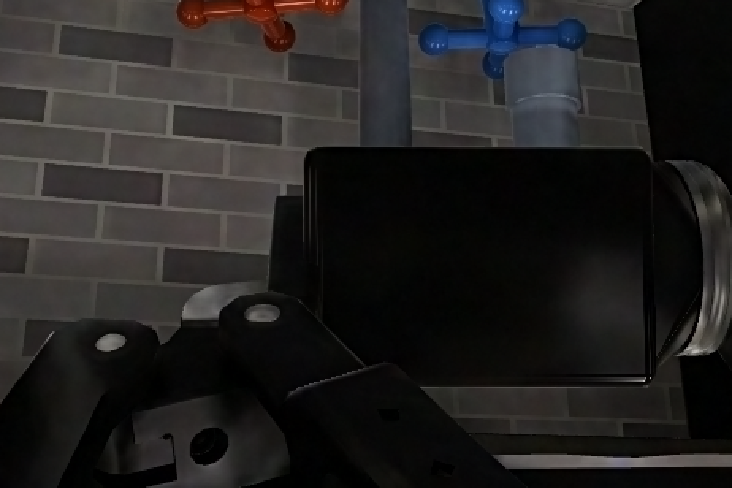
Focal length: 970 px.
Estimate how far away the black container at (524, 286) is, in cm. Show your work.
Real size ≈ 3.5 cm
Edge pixels: (524, 147), (524, 388)
Size in pixels = 388 - 147 = 241 px
Depth = focal length · real size / size in pixels = 970 · 3.5 / 241 = 14.1 cm
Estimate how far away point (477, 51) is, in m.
0.42
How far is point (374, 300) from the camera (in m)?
0.14
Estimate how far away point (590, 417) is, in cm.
37.3
